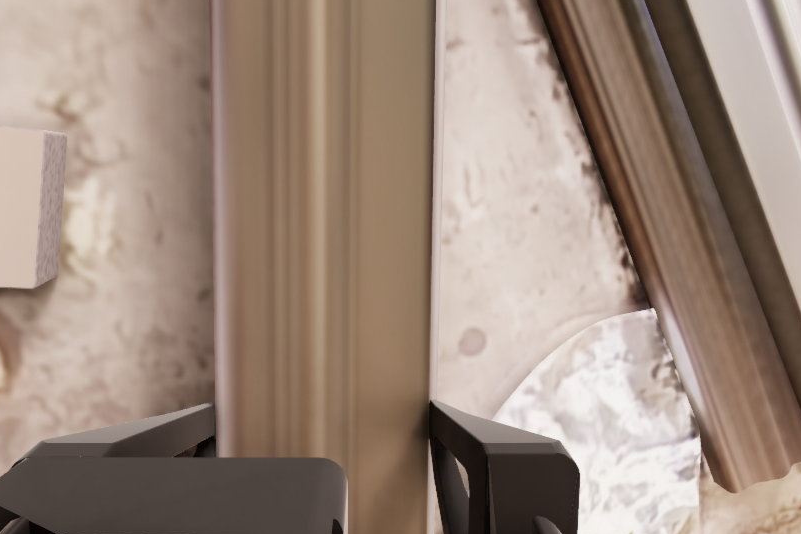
Lining up with the long brown moulding at (664, 176) — what's the left/right and up/down move for the gripper?
16.0 cm to the right and 8.6 cm up

How much reach is still needed along the approach axis to get level with the long brown moulding at (664, 176)?
approximately 6.7 cm

